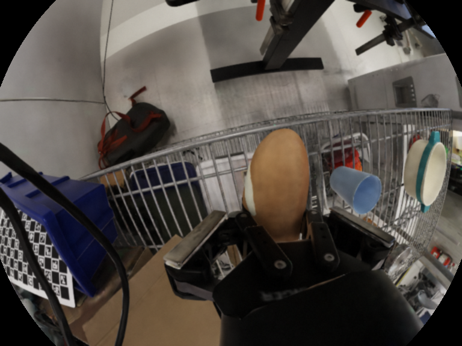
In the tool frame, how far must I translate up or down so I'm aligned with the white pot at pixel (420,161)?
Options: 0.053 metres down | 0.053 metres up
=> 0.053 metres up
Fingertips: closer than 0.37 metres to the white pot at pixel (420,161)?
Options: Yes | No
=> Yes
